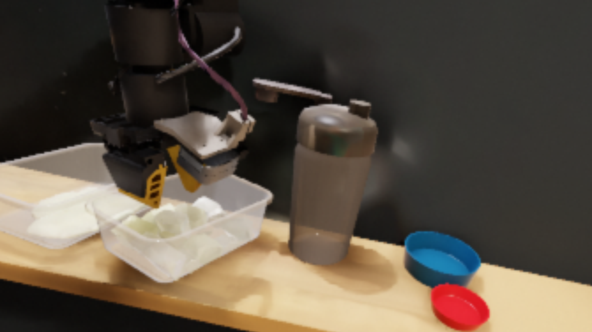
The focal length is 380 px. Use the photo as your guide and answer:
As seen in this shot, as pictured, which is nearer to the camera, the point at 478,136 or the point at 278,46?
the point at 478,136

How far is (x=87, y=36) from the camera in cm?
57.0

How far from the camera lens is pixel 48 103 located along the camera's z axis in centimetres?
61.5

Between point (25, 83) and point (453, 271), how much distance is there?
2.091ft

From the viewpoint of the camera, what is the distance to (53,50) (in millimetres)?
589

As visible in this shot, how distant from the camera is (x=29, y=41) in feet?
1.952

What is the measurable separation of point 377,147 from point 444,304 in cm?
21.7

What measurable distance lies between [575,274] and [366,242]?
1.005ft

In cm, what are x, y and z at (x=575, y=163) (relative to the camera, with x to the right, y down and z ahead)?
(36.7, -0.4, 43.0)

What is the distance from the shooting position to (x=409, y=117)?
477 millimetres

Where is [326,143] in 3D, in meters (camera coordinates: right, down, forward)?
(0.039, -0.022, 0.397)

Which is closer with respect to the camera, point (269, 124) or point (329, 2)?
point (329, 2)

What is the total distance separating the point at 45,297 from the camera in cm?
73.0

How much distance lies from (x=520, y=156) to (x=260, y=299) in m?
0.365

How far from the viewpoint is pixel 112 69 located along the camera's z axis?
574 mm

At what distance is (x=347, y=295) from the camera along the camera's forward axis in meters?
0.411

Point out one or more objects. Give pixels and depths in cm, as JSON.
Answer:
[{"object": "dark grey container", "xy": [313, 218], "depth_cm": 43.3}, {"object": "small red round container", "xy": [455, 309], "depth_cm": 39.3}, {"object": "blue dish", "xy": [432, 271], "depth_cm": 42.0}]
